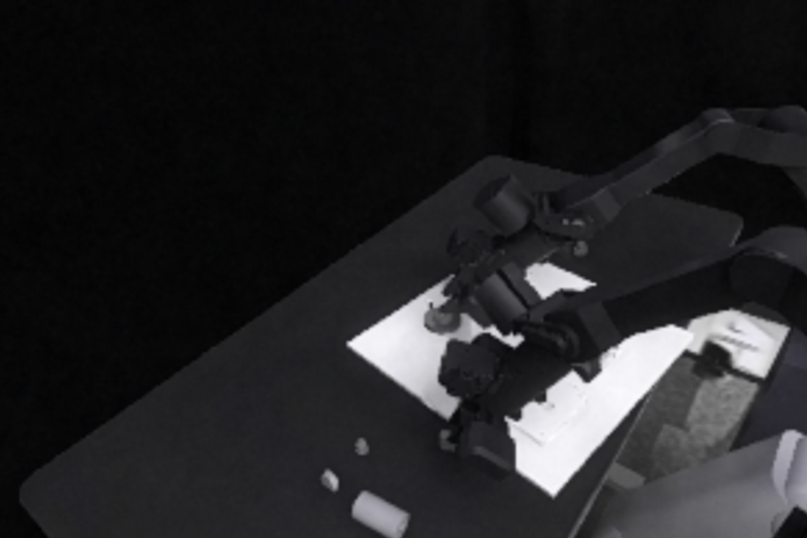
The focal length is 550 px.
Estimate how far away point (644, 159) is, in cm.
68.9
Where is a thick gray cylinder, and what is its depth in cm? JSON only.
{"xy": [389, 525], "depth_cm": 61.1}
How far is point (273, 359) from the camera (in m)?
0.874
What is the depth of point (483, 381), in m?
0.602
